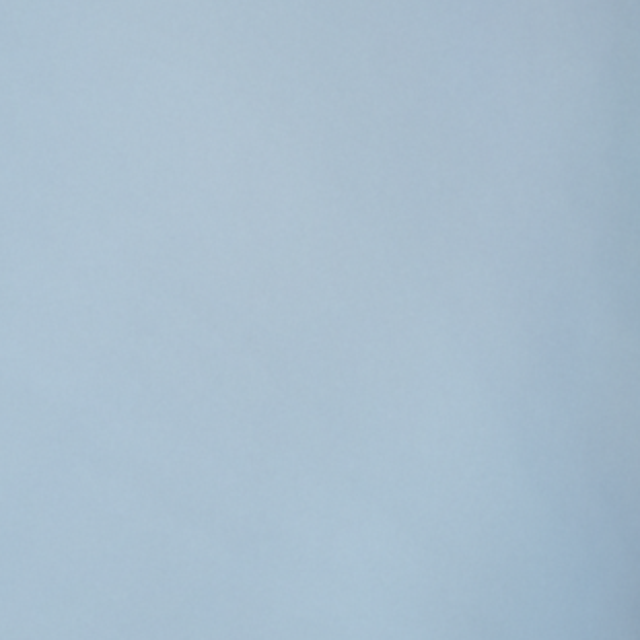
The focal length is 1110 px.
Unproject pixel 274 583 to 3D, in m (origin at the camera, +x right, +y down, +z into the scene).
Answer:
(-0.033, 0.196, 0.817)

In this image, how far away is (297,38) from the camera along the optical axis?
2.536ft

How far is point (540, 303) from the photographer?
1.11 metres

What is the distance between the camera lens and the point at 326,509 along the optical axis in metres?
0.86

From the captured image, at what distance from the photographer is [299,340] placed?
2.656ft

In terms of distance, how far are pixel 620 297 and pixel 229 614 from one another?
0.68 m

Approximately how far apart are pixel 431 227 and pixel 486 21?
0.19 metres

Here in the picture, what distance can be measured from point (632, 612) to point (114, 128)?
1.05 metres

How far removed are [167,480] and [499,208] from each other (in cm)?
45.0

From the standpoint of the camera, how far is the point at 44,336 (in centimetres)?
62.9

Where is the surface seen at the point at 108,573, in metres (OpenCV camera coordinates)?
(-0.131, 0.157, 0.685)

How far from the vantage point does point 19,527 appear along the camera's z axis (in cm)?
62.8

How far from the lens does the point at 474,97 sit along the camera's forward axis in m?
0.96

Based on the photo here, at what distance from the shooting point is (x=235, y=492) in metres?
0.77

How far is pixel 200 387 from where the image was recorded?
2.405ft

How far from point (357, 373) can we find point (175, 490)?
204 mm

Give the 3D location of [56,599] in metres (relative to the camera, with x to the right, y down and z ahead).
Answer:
(-0.156, 0.166, 0.654)

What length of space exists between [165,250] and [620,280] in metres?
0.71
